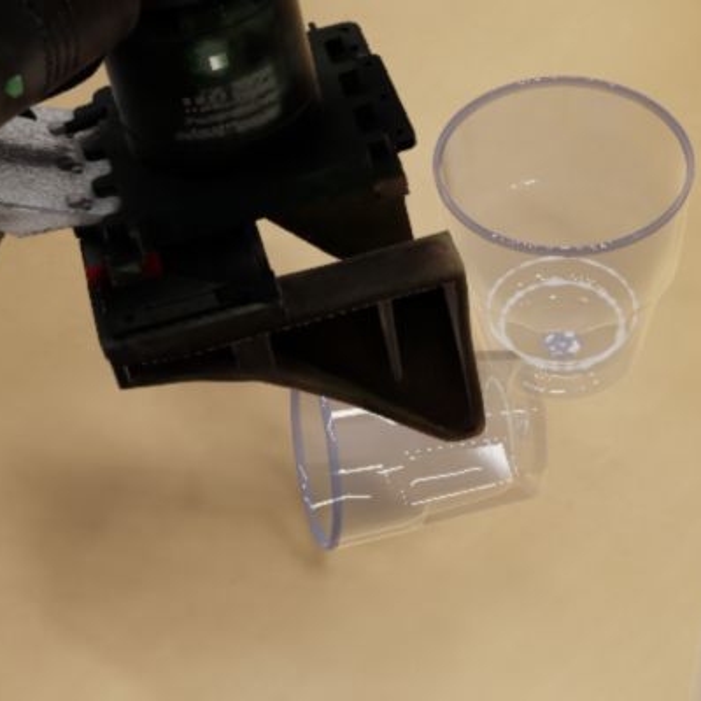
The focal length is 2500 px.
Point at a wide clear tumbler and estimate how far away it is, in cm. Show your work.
Location: (530, 239)
Edge pixels: (563, 75), (563, 401)
Apparent size = 401 - 75 = 326 px
Physical size ≈ 10.9 cm
Depth = focal length × physical size / apparent size = 2500 × 10.9 / 326 = 83.6 cm
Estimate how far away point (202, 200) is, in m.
0.697
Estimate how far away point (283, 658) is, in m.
0.779
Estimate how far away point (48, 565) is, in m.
0.804
